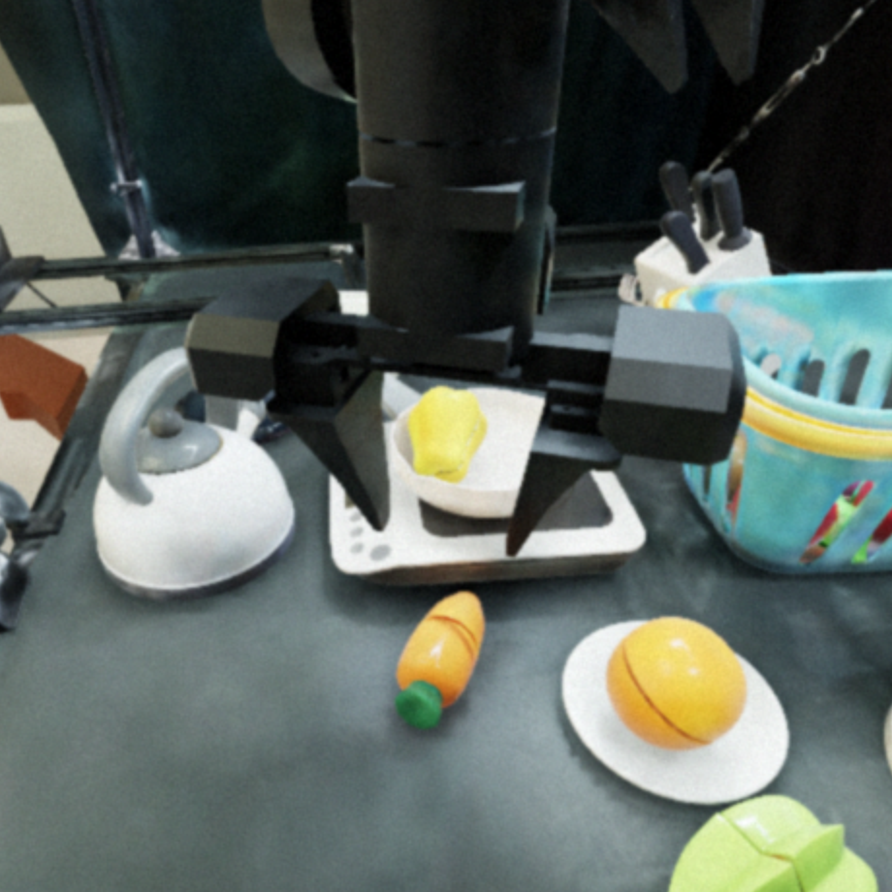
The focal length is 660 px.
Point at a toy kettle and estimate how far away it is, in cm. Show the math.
Location: (206, 522)
Endpoints: (95, 499), (265, 453)
Size in pixels = sqrt((265 - 95)^2 + (499 - 453)^2) = 176 px
True size ≈ 10.4 cm
Depth = focal length * true size / size in pixels = 660 * 10.4 / 176 = 39.0 cm
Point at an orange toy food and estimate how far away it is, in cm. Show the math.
Location: (423, 660)
Endpoints: (407, 722), (456, 624)
Size in pixels = sqrt((456 - 407)^2 + (722 - 624)^2) = 110 px
True size ≈ 5.2 cm
Depth = focal length * true size / size in pixels = 660 * 5.2 / 110 = 31.2 cm
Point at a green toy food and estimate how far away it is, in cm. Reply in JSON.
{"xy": [827, 858], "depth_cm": 23.0}
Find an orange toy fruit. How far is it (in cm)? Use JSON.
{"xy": [673, 666], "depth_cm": 27.4}
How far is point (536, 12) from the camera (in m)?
0.158
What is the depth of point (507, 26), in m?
0.157
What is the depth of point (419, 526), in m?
0.389
